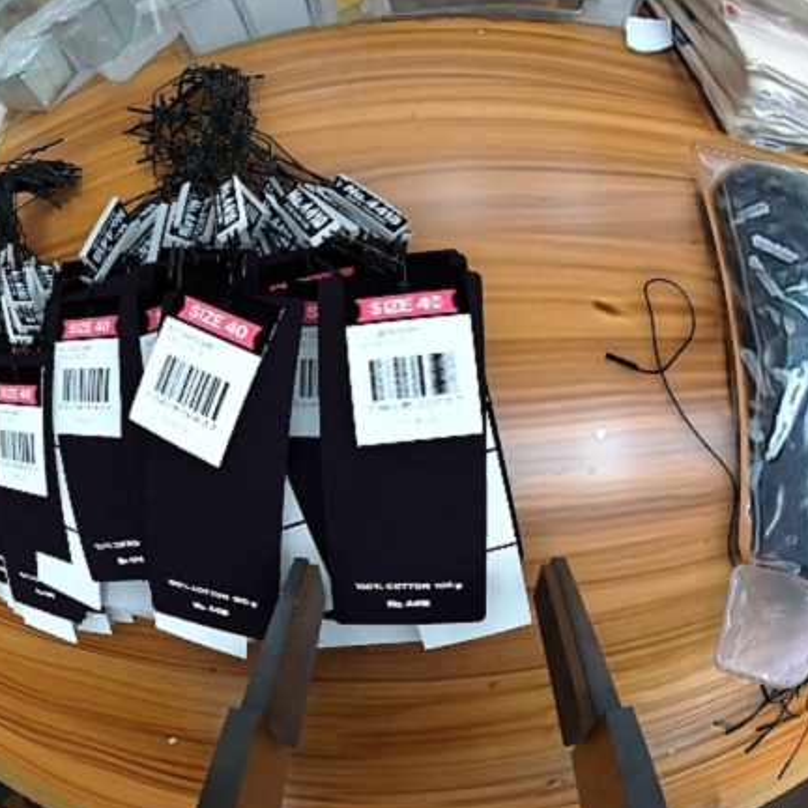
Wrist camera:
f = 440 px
Question: Which of the two, the black tag at 406,423 or the clear plastic packaging at 129,21, is closer to the fingers of the gripper?
(1) the black tag
(2) the clear plastic packaging
Answer: 1

Question: side-to-side offset of the spot at 19,444 from fingertips
(1) 6.4 inches to the left
(2) 6.4 inches to the right
Answer: 1

Question: How far do I need to slide sideways to line up with the spot at 137,156?
(1) 6.2 inches to the left
(2) 6.2 inches to the right
Answer: 1

Question: What does the arm have to do, in the gripper's frame, to bring its fingertips to the spot at 101,577?
(1) 4.9 inches to the right / 0.8 inches up / 0.2 inches forward
(2) 4.9 inches to the right / 0.8 inches down / 0.2 inches forward
(3) 4.9 inches to the left / 0.8 inches up / 0.2 inches forward
(4) 4.9 inches to the left / 0.8 inches down / 0.2 inches forward
Answer: 4

Question: How far forward is the spot at 19,444, measured from the fingertips along where the gripper points?
(1) 1.9 inches
(2) 0.9 inches
Answer: 2

Question: In the direction the gripper is pointing, how far off is the spot at 137,156?
(1) 2.6 inches
(2) 5.5 inches
Answer: 2

